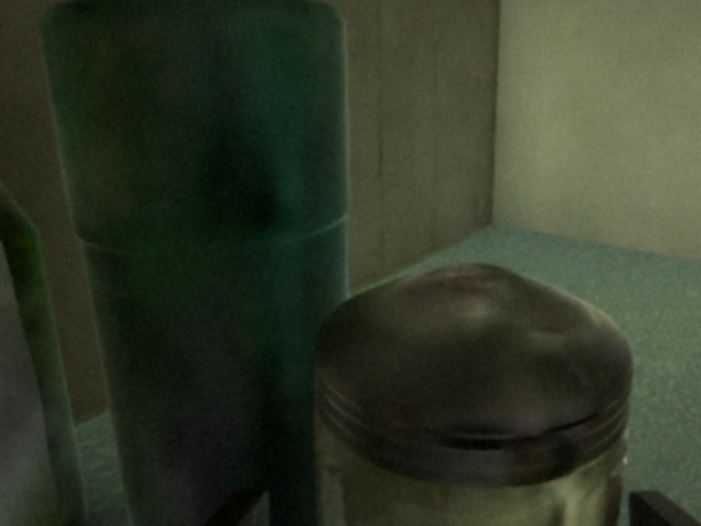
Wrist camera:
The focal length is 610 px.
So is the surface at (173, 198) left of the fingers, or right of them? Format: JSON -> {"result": "left"}
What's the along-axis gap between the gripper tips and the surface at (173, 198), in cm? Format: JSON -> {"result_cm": 0.7}
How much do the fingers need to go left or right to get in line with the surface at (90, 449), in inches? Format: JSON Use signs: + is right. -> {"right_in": -6.7}
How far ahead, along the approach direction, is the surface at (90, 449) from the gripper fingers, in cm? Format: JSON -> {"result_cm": 16.4}
